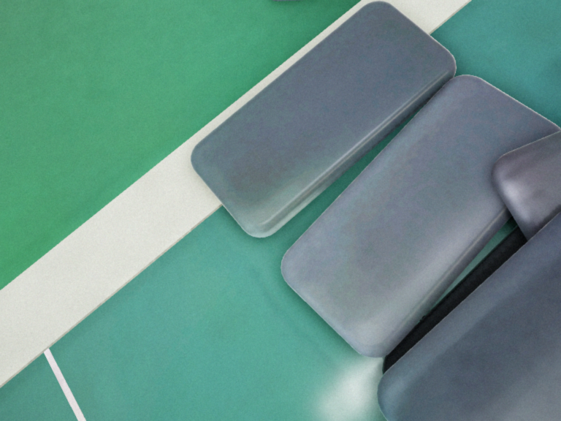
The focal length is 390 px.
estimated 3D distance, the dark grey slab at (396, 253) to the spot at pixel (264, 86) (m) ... 0.099
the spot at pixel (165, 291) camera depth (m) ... 0.168
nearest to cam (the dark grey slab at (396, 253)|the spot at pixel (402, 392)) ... spot at pixel (402, 392)
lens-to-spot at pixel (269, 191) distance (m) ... 0.165
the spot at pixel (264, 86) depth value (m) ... 0.187
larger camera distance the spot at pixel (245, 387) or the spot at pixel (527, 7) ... spot at pixel (527, 7)
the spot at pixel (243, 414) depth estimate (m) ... 0.149
